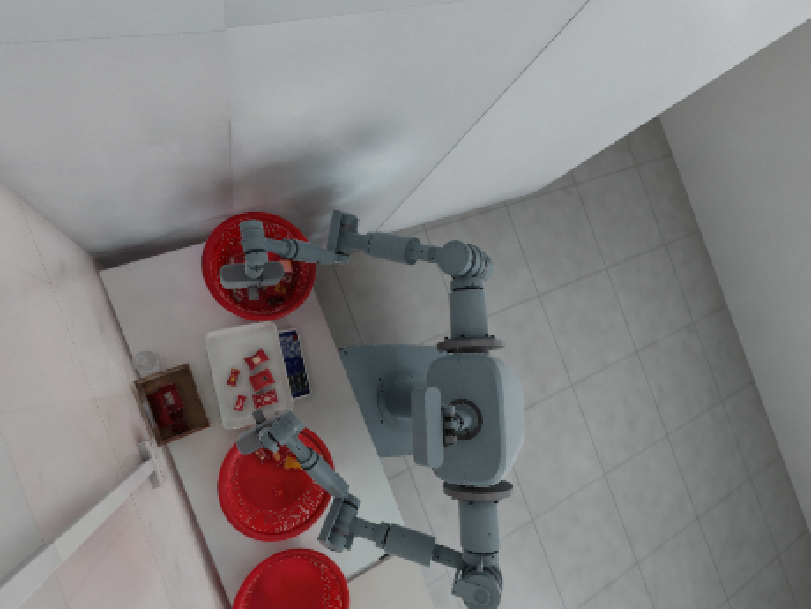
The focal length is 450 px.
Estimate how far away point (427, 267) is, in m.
2.572
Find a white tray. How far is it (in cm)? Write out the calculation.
Location: (263, 334)
Edge pixels: (213, 381), (285, 366)
Apparent size = √((285 − 213)² + (381 − 366)²) = 74 px
Real size ≈ 21.7 cm
Distance = focal length × real size ÷ apparent size = 450 × 21.7 ÷ 74 = 132.0 cm
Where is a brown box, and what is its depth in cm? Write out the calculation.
Location: (191, 403)
Edge pixels: (160, 371), (184, 437)
Apparent size = √((184 − 160)² + (437 − 371)²) = 70 px
Real size ≈ 21.5 cm
Distance = focal length × real size ÷ apparent size = 450 × 21.5 ÷ 70 = 138.2 cm
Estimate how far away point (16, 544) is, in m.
0.508
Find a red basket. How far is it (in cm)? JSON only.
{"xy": [297, 593], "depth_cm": 144.4}
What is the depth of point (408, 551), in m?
1.129
